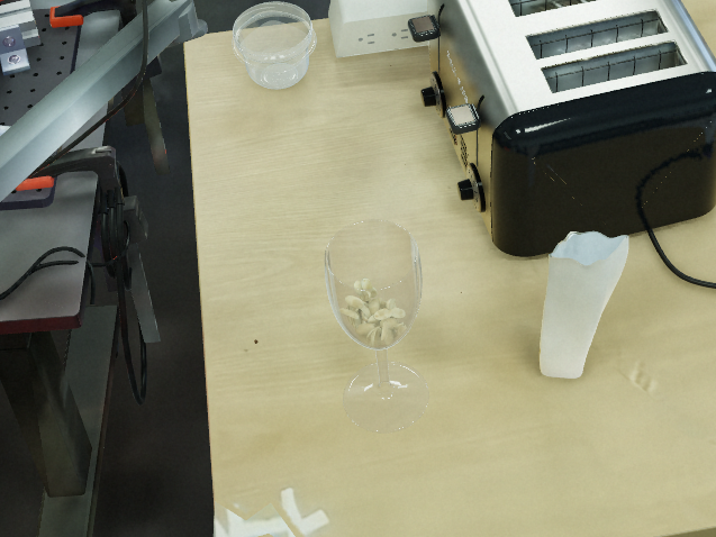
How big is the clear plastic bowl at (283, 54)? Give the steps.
True size ≈ 9.9 cm
Opposite edges: (274, 1), (274, 88)
Apparent size = 88 - 1 = 87 px
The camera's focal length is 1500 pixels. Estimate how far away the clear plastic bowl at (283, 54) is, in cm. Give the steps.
Depth = focal length × true size / apparent size = 1500 × 9.9 / 87 = 170.7 cm
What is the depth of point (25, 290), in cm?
144.7
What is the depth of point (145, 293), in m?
1.67
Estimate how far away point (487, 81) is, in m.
1.43
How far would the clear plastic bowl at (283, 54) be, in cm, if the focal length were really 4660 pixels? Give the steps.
Depth = focal length × true size / apparent size = 4660 × 9.9 / 87 = 530.3 cm
